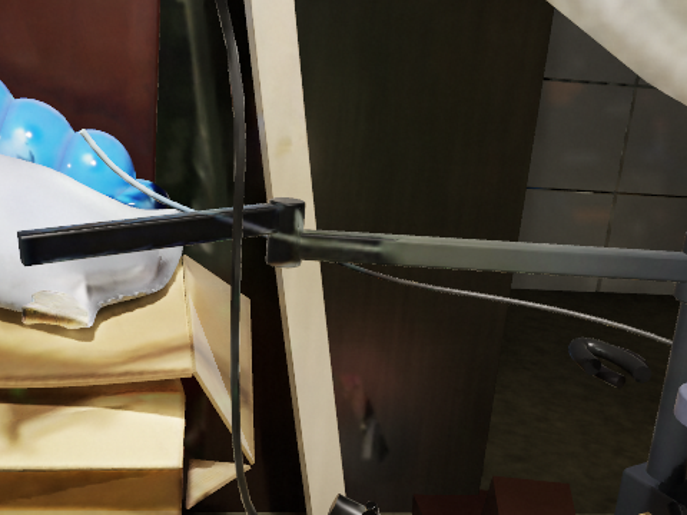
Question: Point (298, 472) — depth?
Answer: 203.6 cm

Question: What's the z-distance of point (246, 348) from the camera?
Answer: 99.4 cm

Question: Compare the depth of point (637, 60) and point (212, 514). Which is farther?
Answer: point (212, 514)

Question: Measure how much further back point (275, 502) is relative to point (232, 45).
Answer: 171.2 cm

